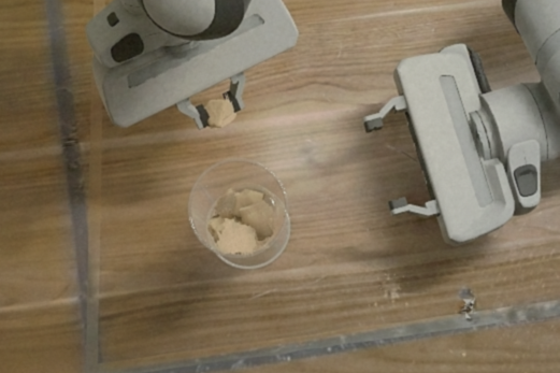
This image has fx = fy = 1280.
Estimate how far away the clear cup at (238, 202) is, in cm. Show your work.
True size ≈ 9.5 cm
Opposite edges: (238, 158), (238, 259)
Apparent size = 259 - 158 = 101 px
Depth = focal length · true size / apparent size = 1280 · 9.5 / 101 = 120.4 cm
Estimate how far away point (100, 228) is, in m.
1.445
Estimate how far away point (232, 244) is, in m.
1.239
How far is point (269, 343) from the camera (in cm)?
141.6
